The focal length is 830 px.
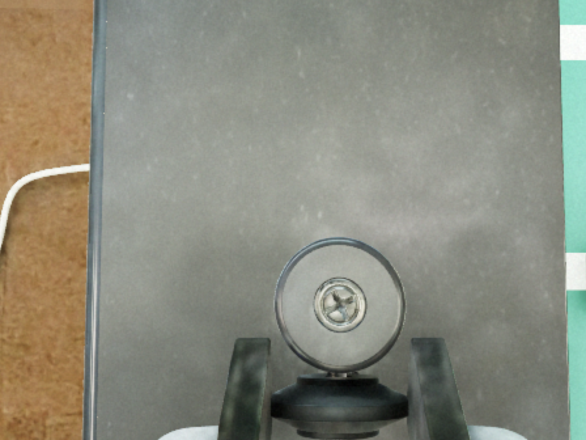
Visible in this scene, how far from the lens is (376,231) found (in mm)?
201

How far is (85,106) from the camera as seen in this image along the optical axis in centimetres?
108.0

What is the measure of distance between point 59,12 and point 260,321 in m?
0.987

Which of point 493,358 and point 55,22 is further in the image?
point 55,22

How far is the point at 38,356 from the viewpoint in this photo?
1.048 meters

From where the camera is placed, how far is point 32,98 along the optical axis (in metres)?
1.083

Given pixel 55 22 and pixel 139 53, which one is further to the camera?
pixel 55 22

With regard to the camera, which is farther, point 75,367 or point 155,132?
point 75,367

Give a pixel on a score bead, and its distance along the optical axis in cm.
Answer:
[361,394], 16.7 cm

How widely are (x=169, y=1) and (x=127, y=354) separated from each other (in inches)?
3.42

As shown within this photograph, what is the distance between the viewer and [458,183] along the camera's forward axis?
20.1cm

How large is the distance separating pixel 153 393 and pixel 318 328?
0.176 ft

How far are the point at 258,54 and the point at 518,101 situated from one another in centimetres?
6.5

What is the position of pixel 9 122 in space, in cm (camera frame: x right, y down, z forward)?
(-36.3, -12.5, 108.0)

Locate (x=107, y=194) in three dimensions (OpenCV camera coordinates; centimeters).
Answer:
(-4.5, -0.6, 20.3)

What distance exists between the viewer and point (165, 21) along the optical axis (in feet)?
0.679

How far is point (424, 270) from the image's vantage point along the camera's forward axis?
19.9 centimetres

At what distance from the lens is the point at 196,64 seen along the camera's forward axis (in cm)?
20.6
